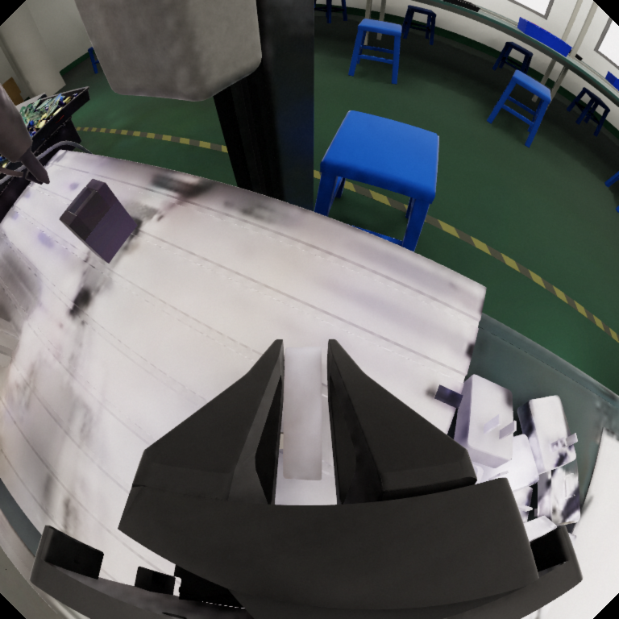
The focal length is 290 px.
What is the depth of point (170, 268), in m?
0.17
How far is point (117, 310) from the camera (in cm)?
16.0
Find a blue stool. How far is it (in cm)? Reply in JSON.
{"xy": [413, 147], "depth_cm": 68.3}
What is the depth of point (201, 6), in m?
0.11
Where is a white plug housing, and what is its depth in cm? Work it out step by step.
Location: (305, 405)
Endpoints: (283, 413), (321, 413)
Size in the image = 321 − 283 = 38 px
True size ≈ 1.4 cm
Distance = focal length × true size ÷ size in the image = 290 × 1.4 ÷ 38 = 10.7 cm
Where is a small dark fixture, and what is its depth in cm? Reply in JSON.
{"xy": [96, 202], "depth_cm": 14.0}
